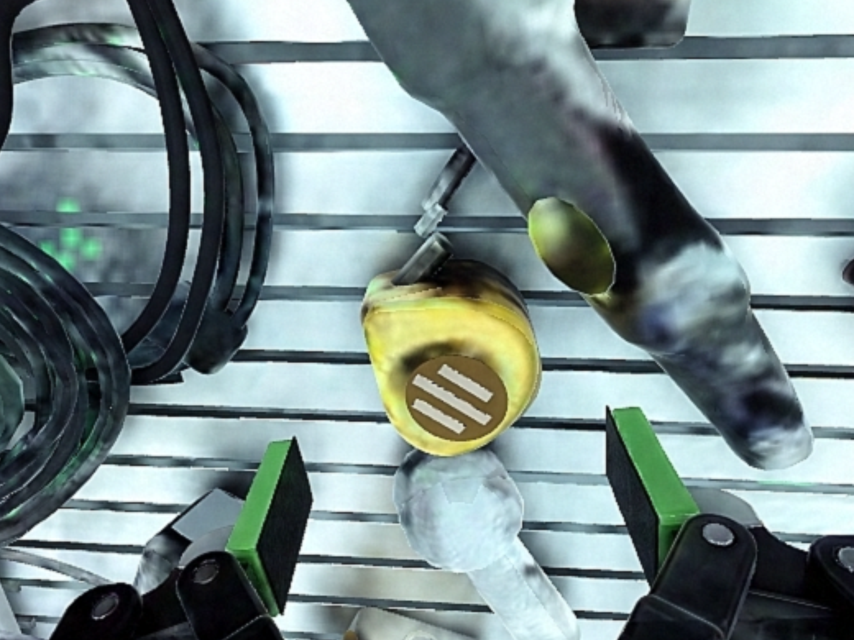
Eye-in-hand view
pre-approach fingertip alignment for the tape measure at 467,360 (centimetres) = right 0.6 and up 0.4
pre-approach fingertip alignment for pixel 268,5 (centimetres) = left 6.3 and up 11.1
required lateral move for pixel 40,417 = left
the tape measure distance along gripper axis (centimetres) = 3.1
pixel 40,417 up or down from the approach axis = down
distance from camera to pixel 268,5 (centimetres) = 18.6
